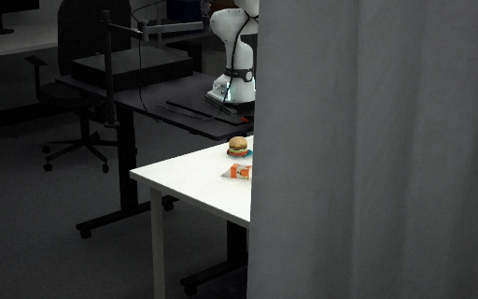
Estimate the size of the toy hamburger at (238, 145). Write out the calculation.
True size: about 7.5 cm
Opposite edges: (238, 136), (238, 156)
Size in pixels = 156 - 136 = 20 px
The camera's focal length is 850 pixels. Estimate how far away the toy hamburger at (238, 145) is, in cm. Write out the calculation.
Depth = focal length * true size / size in pixels = 850 * 7.5 / 20 = 318.8 cm
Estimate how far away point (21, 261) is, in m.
4.12
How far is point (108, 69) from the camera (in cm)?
340.9
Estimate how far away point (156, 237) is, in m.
3.12
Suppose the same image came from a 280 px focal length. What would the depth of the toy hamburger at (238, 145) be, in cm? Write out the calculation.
Depth = focal length * true size / size in pixels = 280 * 7.5 / 20 = 105.0 cm
